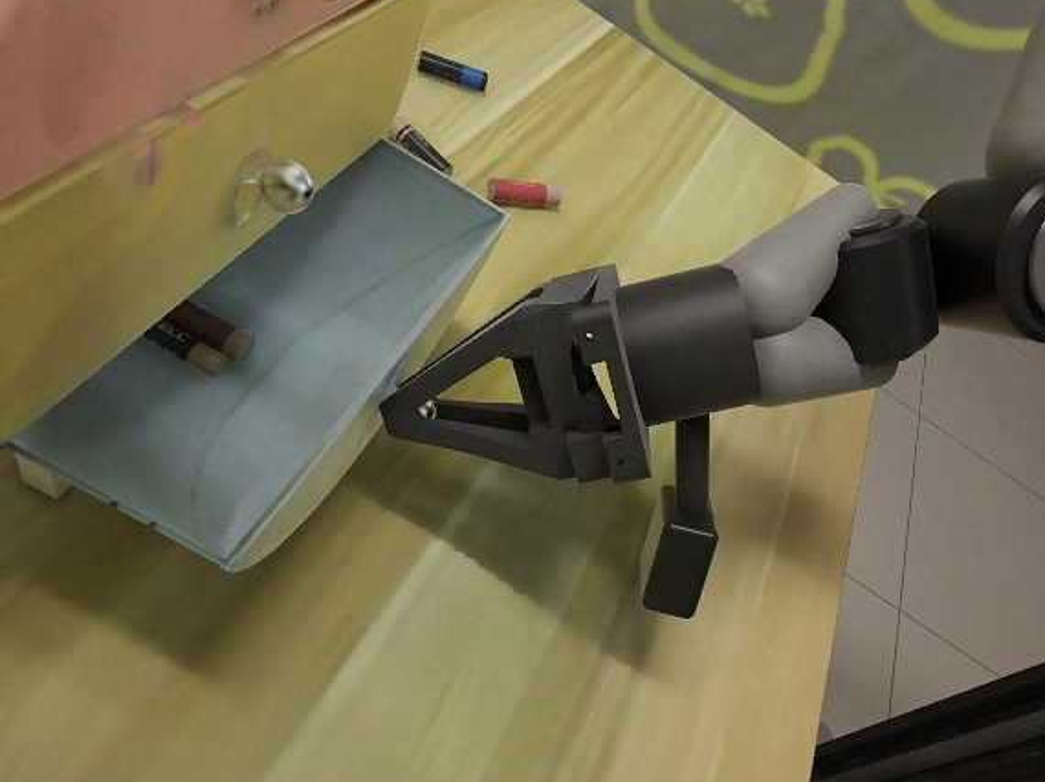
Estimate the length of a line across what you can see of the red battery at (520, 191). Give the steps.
Actual size ≈ 5.2 cm
Edge pixels: (487, 188), (562, 196)
Size in the image = √((562 − 487)² + (196 − 188)²) = 75 px
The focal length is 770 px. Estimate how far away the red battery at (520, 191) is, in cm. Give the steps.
Distance = focal length × actual size / size in the image = 770 × 5.2 / 75 = 53.4 cm
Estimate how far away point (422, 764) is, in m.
0.29
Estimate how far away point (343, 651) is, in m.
0.30
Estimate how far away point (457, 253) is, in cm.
36.9
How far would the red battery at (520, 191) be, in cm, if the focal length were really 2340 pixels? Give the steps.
Distance = focal length × actual size / size in the image = 2340 × 5.2 / 75 = 162.2 cm
